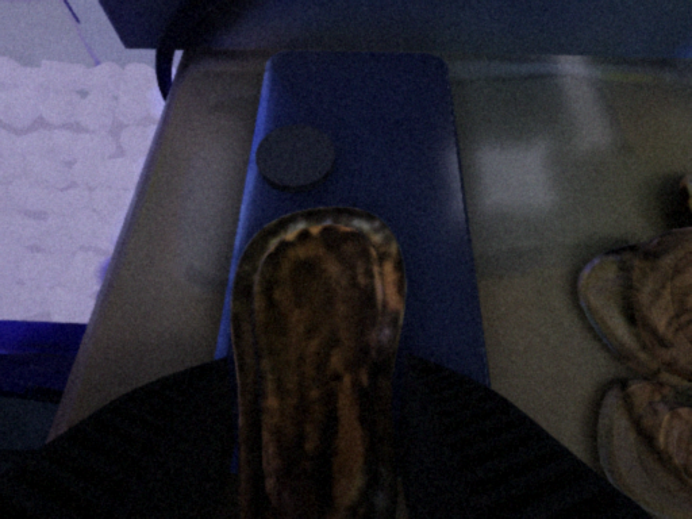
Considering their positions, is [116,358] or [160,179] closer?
[116,358]

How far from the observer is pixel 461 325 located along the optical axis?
0.362ft

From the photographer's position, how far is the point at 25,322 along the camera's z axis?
21.7 cm

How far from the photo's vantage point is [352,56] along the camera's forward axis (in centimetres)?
16.2

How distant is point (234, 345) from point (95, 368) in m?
0.055

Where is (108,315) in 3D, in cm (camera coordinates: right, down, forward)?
(-7.5, 1.8, 12.1)

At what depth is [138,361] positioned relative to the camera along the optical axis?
0.114 metres

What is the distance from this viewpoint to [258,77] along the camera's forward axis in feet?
0.553

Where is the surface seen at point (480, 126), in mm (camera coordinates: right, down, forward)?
(55, -55, 156)

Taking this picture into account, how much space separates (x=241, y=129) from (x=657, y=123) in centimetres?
17.1

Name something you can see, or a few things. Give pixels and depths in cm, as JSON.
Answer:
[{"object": "sandal sole", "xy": [341, 460], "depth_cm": 7.9}, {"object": "cable", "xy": [179, 20], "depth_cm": 15.5}]

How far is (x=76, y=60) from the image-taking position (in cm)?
49.3

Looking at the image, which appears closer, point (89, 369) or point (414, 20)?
point (89, 369)

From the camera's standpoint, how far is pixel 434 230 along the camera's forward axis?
0.407 ft

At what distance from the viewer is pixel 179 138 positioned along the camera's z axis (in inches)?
6.03

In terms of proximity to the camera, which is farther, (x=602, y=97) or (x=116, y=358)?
(x=602, y=97)

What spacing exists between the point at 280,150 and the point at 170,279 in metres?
0.057

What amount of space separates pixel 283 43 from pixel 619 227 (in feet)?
0.523
